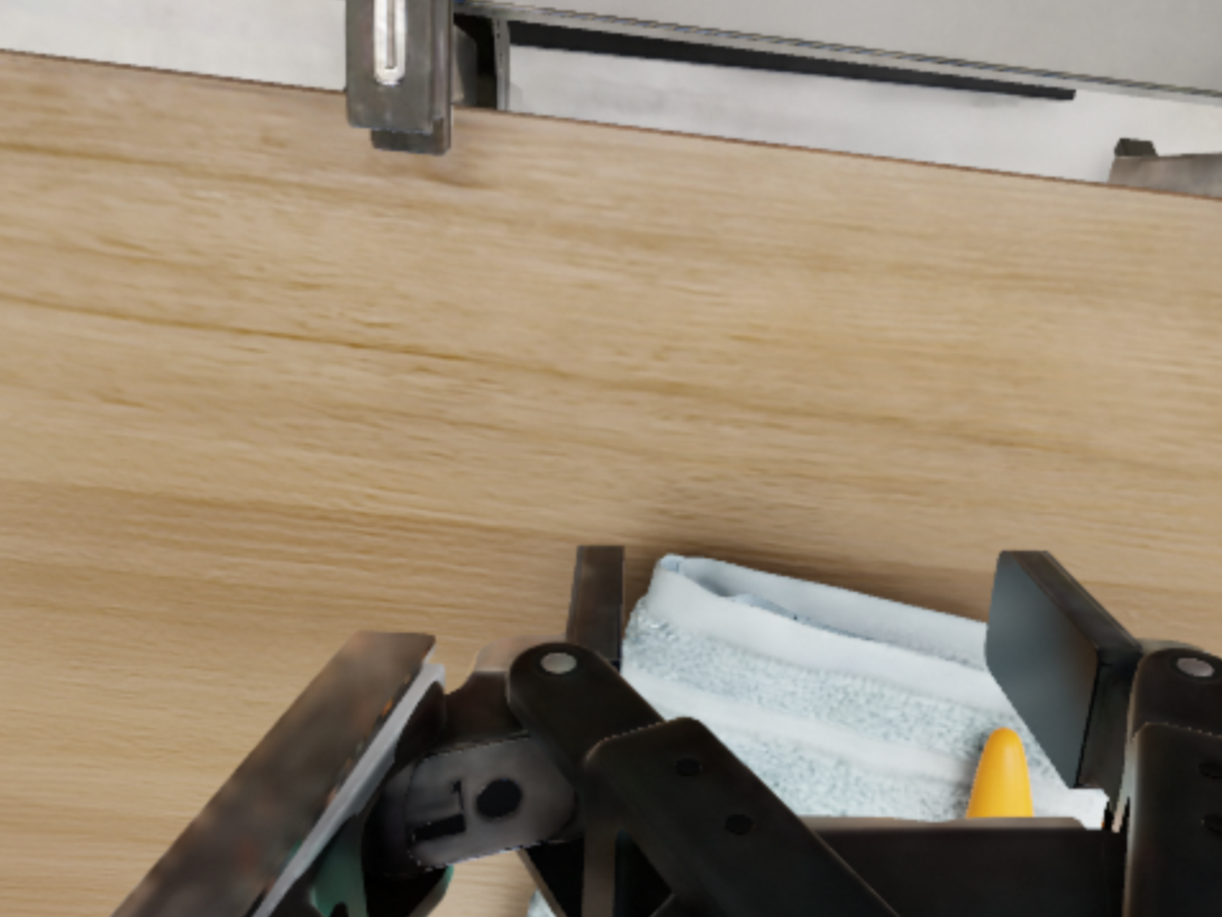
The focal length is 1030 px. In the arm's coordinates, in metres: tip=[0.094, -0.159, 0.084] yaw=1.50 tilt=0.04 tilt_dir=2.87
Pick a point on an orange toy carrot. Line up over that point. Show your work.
Orange toy carrot: at (1008, 772)
Where the gripper would land: (733, 424)
Offset right in the image ≈ 0.078 m
Offset up in the image ≈ -0.089 m
Image right, in the arm's axes = (cos(yaw), sin(yaw)) = (cos(1.50), sin(1.50)) = (0.071, 0.997)
Image up, in the arm's axes = (-sin(yaw), cos(yaw)) = (-0.997, 0.071)
Move = offset right * image right + offset up * image up = 0.078 * (0.071, 0.997) + (-0.089) * (-0.997, 0.071) = (0.094, 0.071) m
New position = tip + move = (0.094, -0.159) + (0.094, 0.071) = (0.188, -0.088) m
Distance to move = sqrt(0.094^2 + 0.071^2) = 0.118 m
Lined up before moving (within 0.02 m)? 0.118 >= 0.02, so no
